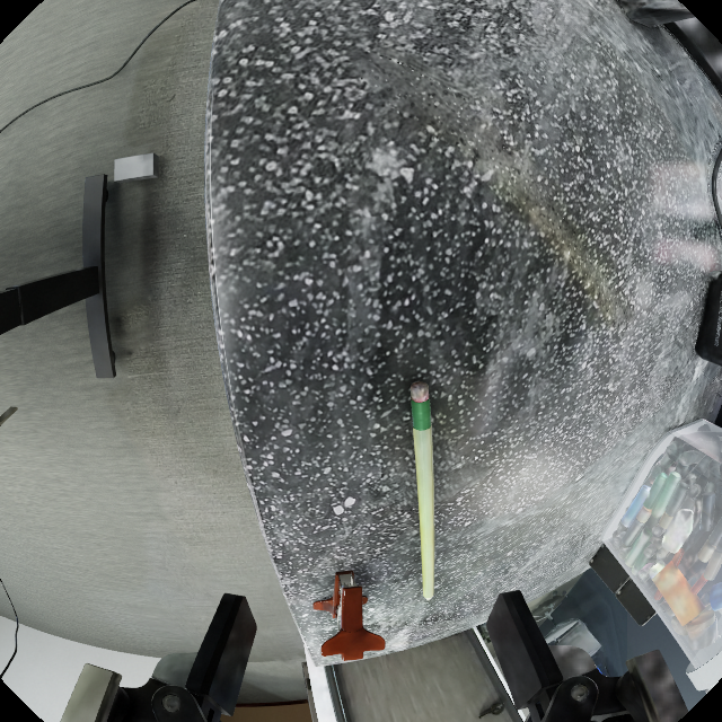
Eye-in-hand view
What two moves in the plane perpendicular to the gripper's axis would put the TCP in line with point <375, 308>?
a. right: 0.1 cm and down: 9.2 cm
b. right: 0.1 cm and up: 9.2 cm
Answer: b
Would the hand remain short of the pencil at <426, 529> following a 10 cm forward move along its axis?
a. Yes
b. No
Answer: b
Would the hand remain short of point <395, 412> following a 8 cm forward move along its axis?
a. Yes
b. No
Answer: b
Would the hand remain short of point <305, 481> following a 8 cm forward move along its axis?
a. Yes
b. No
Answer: b
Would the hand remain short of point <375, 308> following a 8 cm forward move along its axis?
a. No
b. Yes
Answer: a
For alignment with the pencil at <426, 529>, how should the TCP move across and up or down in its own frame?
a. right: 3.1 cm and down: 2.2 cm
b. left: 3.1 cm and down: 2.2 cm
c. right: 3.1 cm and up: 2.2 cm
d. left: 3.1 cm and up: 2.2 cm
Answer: a
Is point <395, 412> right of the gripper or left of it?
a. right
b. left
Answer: a
